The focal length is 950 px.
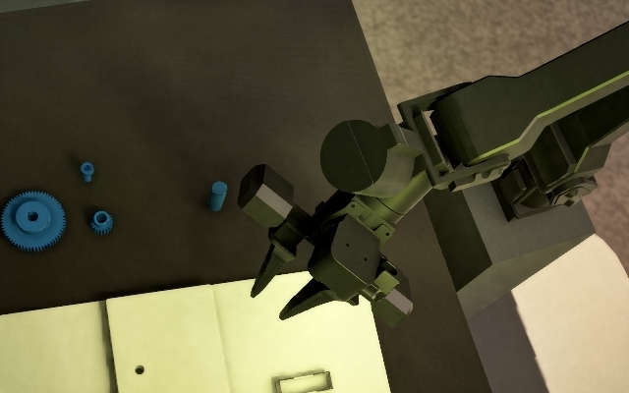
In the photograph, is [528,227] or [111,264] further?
[528,227]

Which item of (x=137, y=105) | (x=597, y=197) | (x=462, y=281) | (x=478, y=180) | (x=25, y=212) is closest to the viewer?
(x=478, y=180)

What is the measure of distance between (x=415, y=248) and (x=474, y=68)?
1.207m

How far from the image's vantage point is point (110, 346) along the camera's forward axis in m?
0.938

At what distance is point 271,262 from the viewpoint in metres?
0.846

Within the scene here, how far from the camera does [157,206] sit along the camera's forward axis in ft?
3.303

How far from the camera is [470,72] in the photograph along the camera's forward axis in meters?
2.172

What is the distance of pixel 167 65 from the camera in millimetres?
1069

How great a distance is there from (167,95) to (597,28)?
1.526 meters

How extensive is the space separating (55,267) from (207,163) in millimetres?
196

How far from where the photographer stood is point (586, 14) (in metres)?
2.302

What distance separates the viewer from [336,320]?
99.6 cm

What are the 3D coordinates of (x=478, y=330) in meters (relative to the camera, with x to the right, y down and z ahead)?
(0.280, 0.229, 1.626)

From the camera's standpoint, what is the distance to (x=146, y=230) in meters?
0.995

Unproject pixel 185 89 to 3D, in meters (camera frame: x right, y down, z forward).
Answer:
(-0.144, -0.119, 1.063)

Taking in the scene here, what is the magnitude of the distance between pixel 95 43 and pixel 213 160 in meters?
0.188

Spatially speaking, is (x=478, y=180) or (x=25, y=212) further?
(x=25, y=212)
